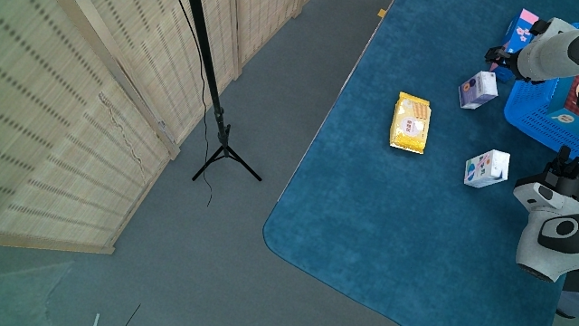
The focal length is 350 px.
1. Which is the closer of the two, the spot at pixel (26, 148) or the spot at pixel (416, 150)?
Of the spot at pixel (26, 148) and the spot at pixel (416, 150), nearest the camera position is the spot at pixel (26, 148).
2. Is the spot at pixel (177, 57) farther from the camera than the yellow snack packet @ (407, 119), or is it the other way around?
Measured from the camera, the farther of the spot at pixel (177, 57) and the yellow snack packet @ (407, 119) is the spot at pixel (177, 57).
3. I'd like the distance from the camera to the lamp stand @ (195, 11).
The lamp stand @ (195, 11) has a depth from the camera of 60.4 cm.
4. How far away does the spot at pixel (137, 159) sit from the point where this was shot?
The range from the camera to the spot at pixel (137, 159) is 123.1 cm.
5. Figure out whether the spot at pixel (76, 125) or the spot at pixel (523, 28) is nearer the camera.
Between the spot at pixel (523, 28) and the spot at pixel (76, 125), the one more in the foreground is the spot at pixel (76, 125).
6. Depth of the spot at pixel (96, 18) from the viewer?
The camera's distance to the spot at pixel (96, 18) comes out to 70.7 cm.
